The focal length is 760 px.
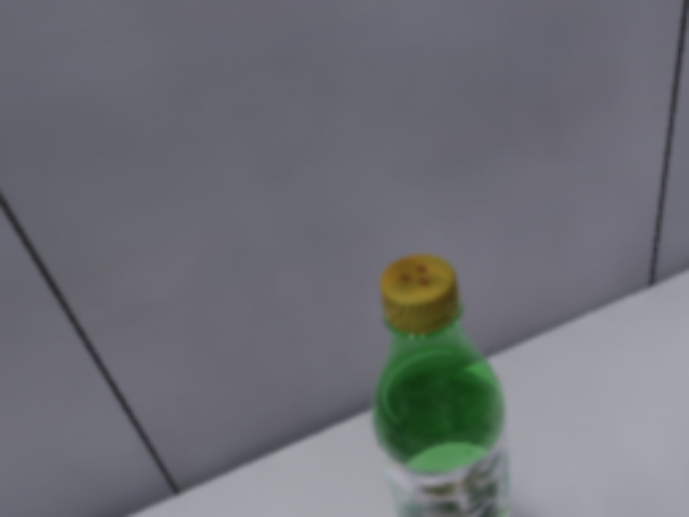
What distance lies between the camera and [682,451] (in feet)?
1.57

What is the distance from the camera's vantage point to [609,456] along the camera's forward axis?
0.49m

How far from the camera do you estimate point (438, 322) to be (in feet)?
0.96

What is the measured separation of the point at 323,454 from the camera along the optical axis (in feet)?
1.79

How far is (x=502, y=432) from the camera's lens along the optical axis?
0.33 meters

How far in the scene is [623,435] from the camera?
0.50m

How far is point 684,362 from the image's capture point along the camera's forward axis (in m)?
0.54
